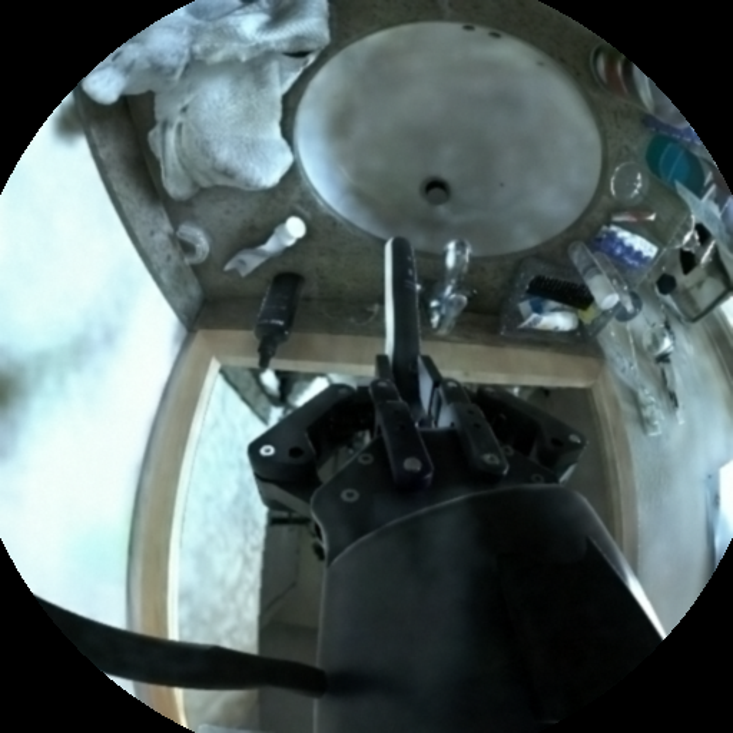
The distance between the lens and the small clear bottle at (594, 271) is 28.4 cm.
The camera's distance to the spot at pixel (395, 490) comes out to 7.5 cm.
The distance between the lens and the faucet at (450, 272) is 32.3 cm.
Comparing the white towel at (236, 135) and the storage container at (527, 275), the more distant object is the storage container.
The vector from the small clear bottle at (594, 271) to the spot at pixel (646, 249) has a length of 17.6 cm.
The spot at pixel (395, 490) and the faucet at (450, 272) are 30.7 cm apart.
